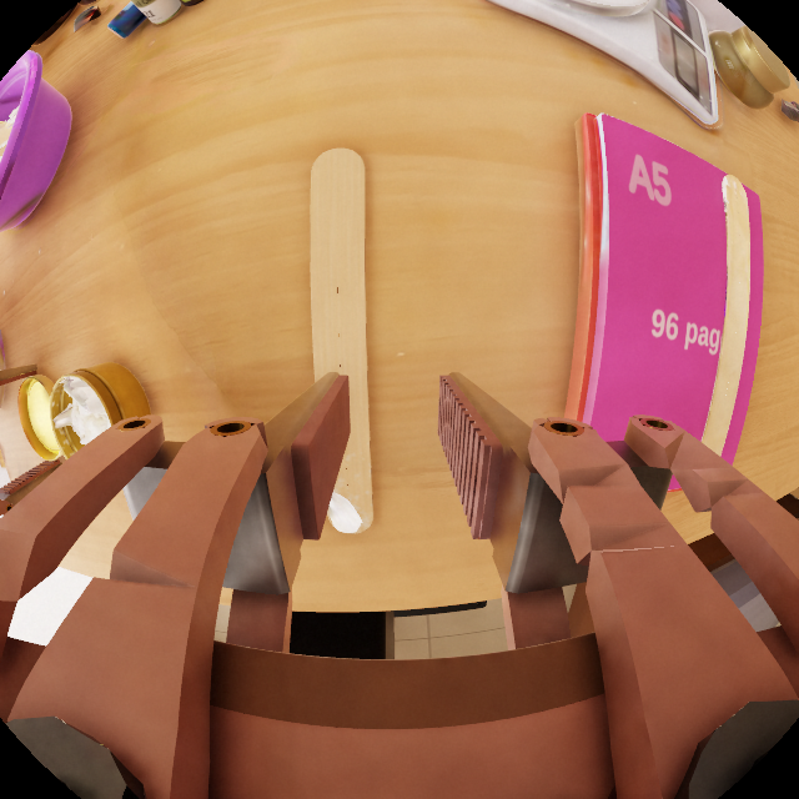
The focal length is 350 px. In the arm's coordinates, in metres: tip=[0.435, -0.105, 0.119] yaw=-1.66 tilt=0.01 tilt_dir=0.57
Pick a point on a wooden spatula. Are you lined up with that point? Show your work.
Wooden spatula: pixel (338, 282)
Going straight down, the gripper lands at: (393, 370)
Gap right in the picture ~ -0.026 m
Gap up in the picture ~ 0.042 m
Picture right, in the arm's axes = (cos(yaw), sin(yaw)) = (cos(-1.66), sin(-1.66)) = (-0.089, -0.996)
Picture up, in the arm's axes = (-sin(yaw), cos(yaw)) = (0.996, -0.089)
Move = gap right * picture right + gap up * picture up = -0.026 * (-0.089, -0.996) + 0.042 * (0.996, -0.089) = (0.044, 0.022) m
New position = tip + move = (0.435, -0.105) + (0.044, 0.022) = (0.479, -0.083) m
Length of the move = sqrt(0.044**2 + 0.022**2) = 0.049 m
Lined up (within 0.02 m)? 0.049 >= 0.02, so no
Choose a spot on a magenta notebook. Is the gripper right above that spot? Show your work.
Magenta notebook: pixel (657, 202)
Going straight down, the gripper lands at: (393, 370)
Gap right in the picture ~ 0.133 m
Gap up in the picture ~ 0.094 m
Picture right, in the arm's axes = (cos(yaw), sin(yaw)) = (cos(-1.66), sin(-1.66)) = (-0.089, -0.996)
Picture up, in the arm's axes = (-sin(yaw), cos(yaw)) = (0.996, -0.089)
Move = gap right * picture right + gap up * picture up = 0.133 * (-0.089, -0.996) + 0.094 * (0.996, -0.089) = (0.082, -0.141) m
New position = tip + move = (0.435, -0.105) + (0.082, -0.141) = (0.517, -0.246) m
Length of the move = sqrt(0.082**2 + (-0.141)**2) = 0.163 m
Lined up (within 0.02 m)? 0.163 >= 0.02, so no
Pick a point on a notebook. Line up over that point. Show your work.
Notebook: pixel (587, 209)
Going straight down, the gripper lands at: (393, 370)
Gap right in the picture ~ 0.095 m
Gap up in the picture ~ 0.085 m
Picture right, in the arm's axes = (cos(yaw), sin(yaw)) = (cos(-1.66), sin(-1.66)) = (-0.089, -0.996)
Picture up, in the arm's axes = (-sin(yaw), cos(yaw)) = (0.996, -0.089)
Move = gap right * picture right + gap up * picture up = 0.095 * (-0.089, -0.996) + 0.085 * (0.996, -0.089) = (0.076, -0.102) m
New position = tip + move = (0.435, -0.105) + (0.076, -0.102) = (0.511, -0.207) m
Length of the move = sqrt(0.076**2 + (-0.102)**2) = 0.127 m
Lined up to begin with (within 0.02 m)? 0.127 >= 0.02, so no
